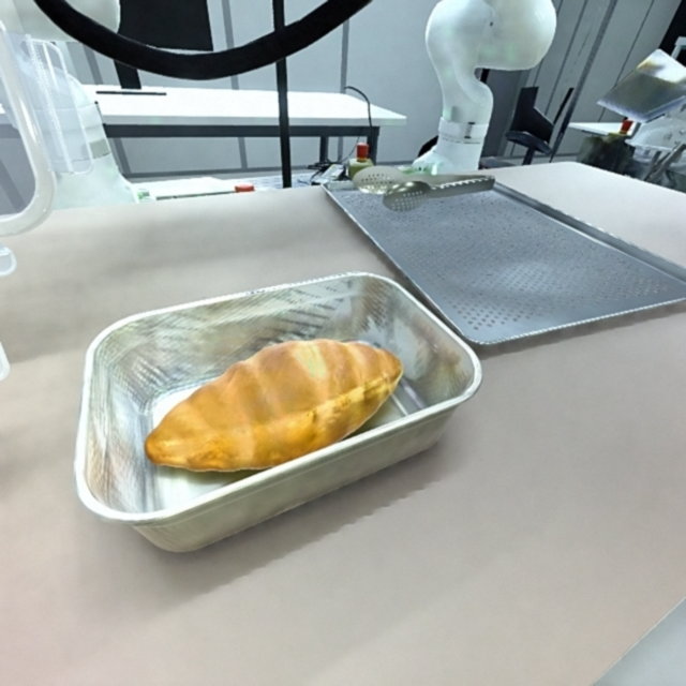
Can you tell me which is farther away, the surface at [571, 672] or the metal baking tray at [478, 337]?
the metal baking tray at [478, 337]
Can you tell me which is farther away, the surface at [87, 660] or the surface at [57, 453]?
the surface at [57, 453]
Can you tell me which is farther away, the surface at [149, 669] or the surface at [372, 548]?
the surface at [372, 548]
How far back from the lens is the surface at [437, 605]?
15.0 cm
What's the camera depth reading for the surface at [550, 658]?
13.8 cm
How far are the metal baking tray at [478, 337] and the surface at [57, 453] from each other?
29.5 cm
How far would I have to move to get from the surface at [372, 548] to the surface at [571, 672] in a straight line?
8.6 cm
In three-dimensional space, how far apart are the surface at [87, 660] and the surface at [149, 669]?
2.4 cm
